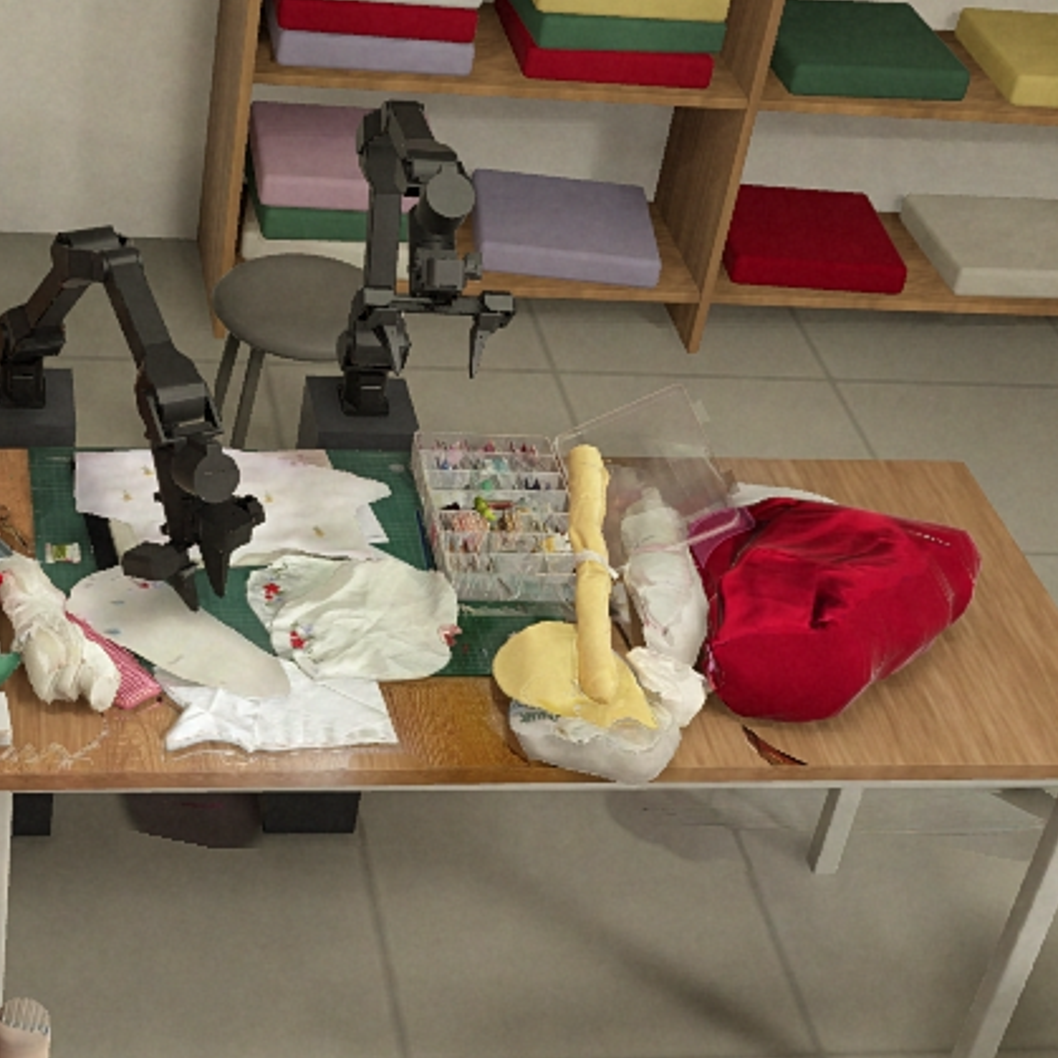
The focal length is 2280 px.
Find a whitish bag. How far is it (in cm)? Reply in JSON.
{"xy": [612, 753], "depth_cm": 250.1}
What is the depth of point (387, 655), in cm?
264.6
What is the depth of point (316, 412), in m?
3.06
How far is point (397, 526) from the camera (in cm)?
286.2
